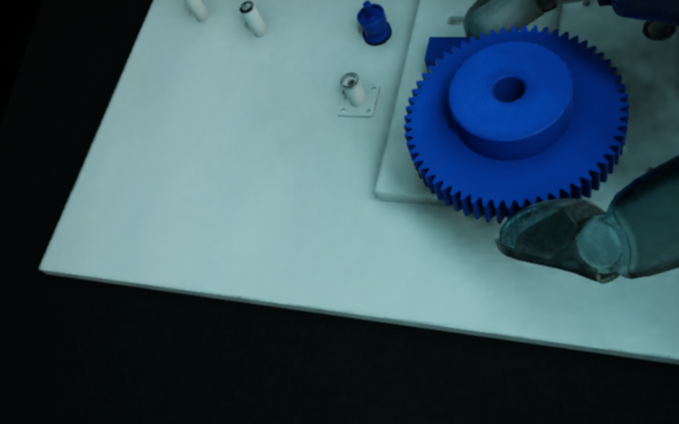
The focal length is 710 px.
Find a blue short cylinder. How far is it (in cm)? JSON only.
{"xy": [367, 18], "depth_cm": 33.2}
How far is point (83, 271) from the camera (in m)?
0.329
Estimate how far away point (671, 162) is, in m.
0.153
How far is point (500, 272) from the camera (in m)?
0.272
